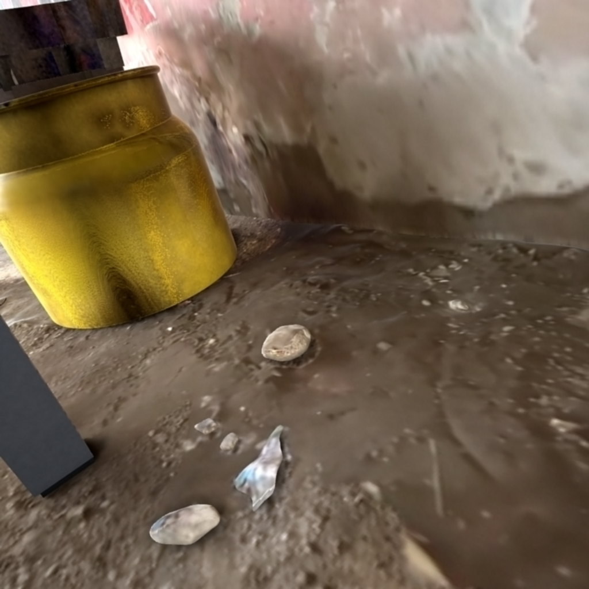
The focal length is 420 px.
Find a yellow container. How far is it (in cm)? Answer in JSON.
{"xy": [128, 169], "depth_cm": 43.7}
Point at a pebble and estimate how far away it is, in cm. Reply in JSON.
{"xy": [168, 527], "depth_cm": 23.2}
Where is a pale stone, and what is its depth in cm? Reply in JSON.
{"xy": [285, 338], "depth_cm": 35.8}
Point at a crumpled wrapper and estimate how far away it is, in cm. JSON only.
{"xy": [252, 479], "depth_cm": 25.8}
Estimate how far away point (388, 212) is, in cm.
52.2
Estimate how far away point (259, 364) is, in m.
0.37
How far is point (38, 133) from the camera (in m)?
0.41
